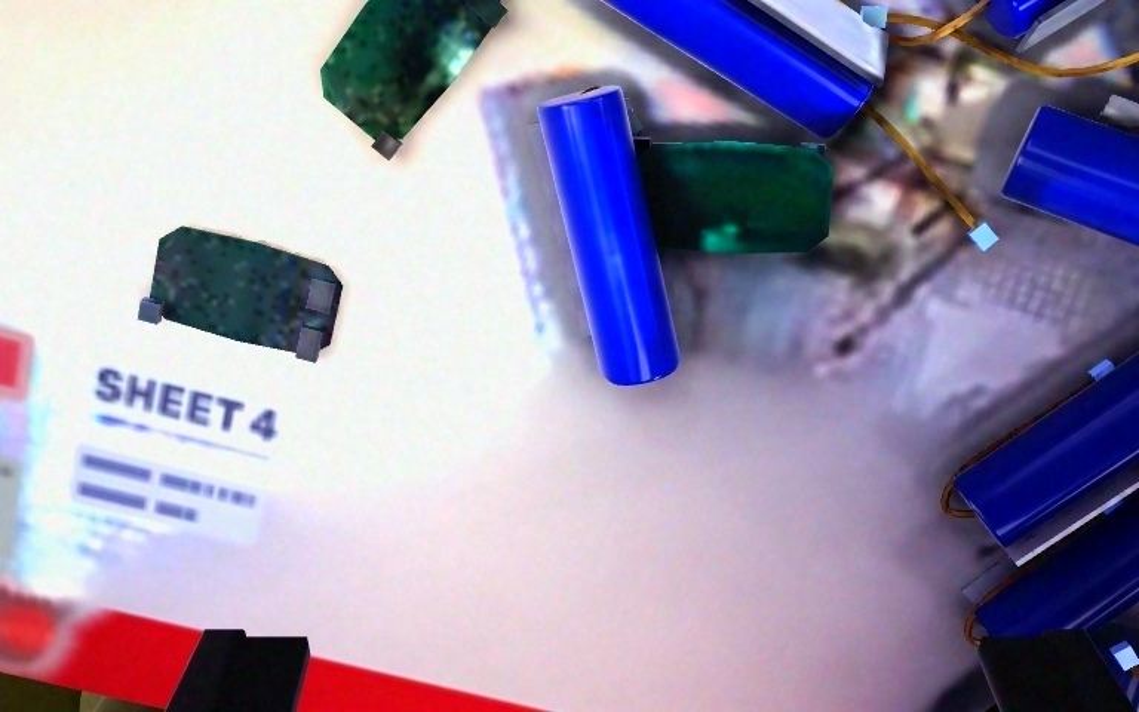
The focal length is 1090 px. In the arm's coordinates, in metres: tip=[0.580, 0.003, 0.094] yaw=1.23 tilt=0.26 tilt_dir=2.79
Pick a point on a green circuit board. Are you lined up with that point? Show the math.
Green circuit board: at (214, 292)
Spot straight below the gripper: (607, 361)
Gap right in the image ≈ -0.092 m
Gap up in the image ≈ 0.012 m
Image right, in the arm's axes = (cos(yaw), sin(yaw)) = (cos(1.23), sin(1.23)) = (0.334, 0.942)
Image up, in the arm's axes = (-sin(yaw), cos(yaw)) = (-0.942, 0.334)
Move = gap right * image right + gap up * image up = -0.092 * (0.334, 0.942) + 0.012 * (-0.942, 0.334) = (-0.042, -0.083) m
New position = tip + move = (0.580, 0.003) + (-0.042, -0.083) = (0.538, -0.080) m
Distance to move = sqrt((-0.042)^2 + (-0.083)^2) = 0.093 m
Lined up (within 0.02 m)? 0.093 >= 0.02, so no
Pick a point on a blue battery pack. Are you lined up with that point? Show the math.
Blue battery pack: at (1012, 22)
Spot straight below the gripper: (607, 361)
Gap right in the image ≈ 0.082 m
Gap up in the image ≈ 0.071 m
Image right, in the arm's axes = (cos(yaw), sin(yaw)) = (cos(1.23), sin(1.23)) = (0.334, 0.942)
Image up, in the arm's axes = (-sin(yaw), cos(yaw)) = (-0.942, 0.334)
Move = gap right * image right + gap up * image up = 0.082 * (0.334, 0.942) + 0.071 * (-0.942, 0.334) = (-0.039, 0.101) m
New position = tip + move = (0.580, 0.003) + (-0.039, 0.101) = (0.541, 0.104) m
Distance to move = sqrt((-0.039)^2 + 0.101^2) = 0.108 m
Lined up (within 0.02 m)? 0.108 >= 0.02, so no
